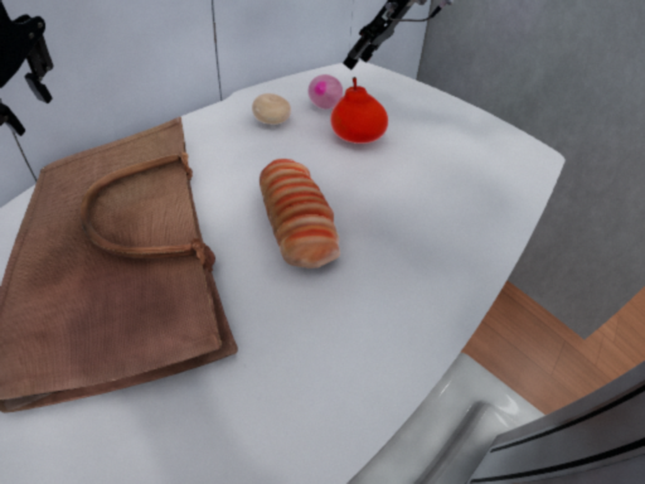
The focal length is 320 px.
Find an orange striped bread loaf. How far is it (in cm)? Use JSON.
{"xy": [296, 195], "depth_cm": 30.7}
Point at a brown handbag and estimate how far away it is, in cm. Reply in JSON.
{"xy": [90, 309], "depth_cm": 23.1}
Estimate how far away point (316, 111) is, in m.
0.546
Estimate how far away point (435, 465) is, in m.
0.513
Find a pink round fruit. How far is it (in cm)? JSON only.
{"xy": [325, 91], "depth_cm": 50.7}
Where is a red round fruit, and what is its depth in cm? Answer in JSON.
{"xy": [363, 117], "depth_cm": 42.3}
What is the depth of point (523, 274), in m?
1.159
